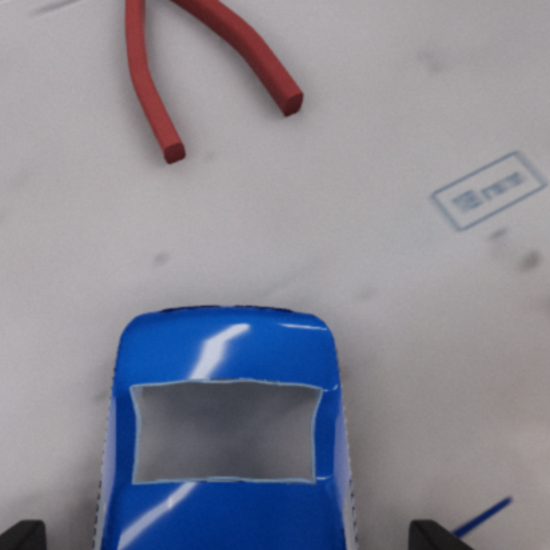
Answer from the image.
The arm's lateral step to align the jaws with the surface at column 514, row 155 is 9.0 cm right.
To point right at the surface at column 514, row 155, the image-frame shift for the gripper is up.
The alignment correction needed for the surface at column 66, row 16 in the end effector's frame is 6.1 cm left and 14.1 cm up.
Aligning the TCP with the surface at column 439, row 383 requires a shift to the right.
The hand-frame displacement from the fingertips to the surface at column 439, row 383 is 5.5 cm right, 2.2 cm up and 2.5 cm forward.
